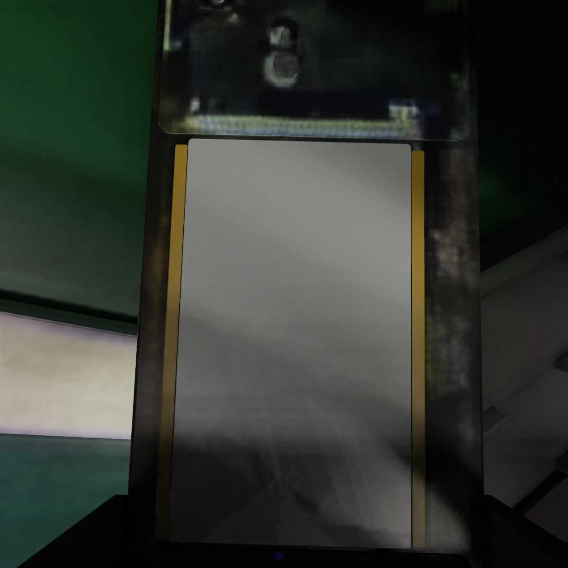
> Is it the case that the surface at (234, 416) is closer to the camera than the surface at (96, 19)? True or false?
True
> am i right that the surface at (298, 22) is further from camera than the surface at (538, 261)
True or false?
False
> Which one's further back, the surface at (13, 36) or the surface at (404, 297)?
The surface at (13, 36)
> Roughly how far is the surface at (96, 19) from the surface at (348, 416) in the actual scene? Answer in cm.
Approximately 16.8 cm
